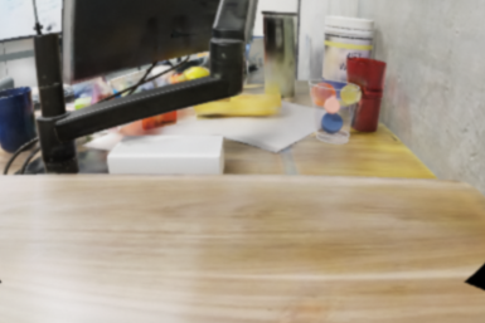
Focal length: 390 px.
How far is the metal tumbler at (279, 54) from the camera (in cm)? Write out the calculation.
Actual size ≈ 7.3 cm
Endpoints: (264, 54), (295, 54)
Apparent size = 295 − 264 = 31 px
Distance from the camera = focal length × actual size ÷ apparent size = 390 × 7.3 ÷ 31 = 91.8 cm
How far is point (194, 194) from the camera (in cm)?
38.2
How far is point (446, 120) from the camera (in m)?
0.508
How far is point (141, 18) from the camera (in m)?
0.612
